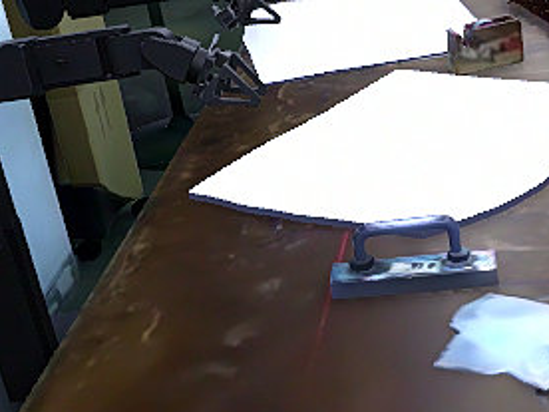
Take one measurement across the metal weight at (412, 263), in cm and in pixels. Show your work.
Actual size ≈ 8.6 cm
Opposite edges: (408, 217), (415, 292)
Apparent size = √((415 − 408)² + (292 − 217)²) = 75 px
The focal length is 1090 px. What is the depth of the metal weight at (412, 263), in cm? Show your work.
Distance from the camera = focal length × actual size / apparent size = 1090 × 8.6 / 75 = 125.0 cm
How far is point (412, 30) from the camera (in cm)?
215.9
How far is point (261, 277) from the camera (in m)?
1.323
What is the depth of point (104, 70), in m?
1.720
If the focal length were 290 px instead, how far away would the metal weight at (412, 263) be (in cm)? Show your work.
Distance from the camera = focal length × actual size / apparent size = 290 × 8.6 / 75 = 33.3 cm
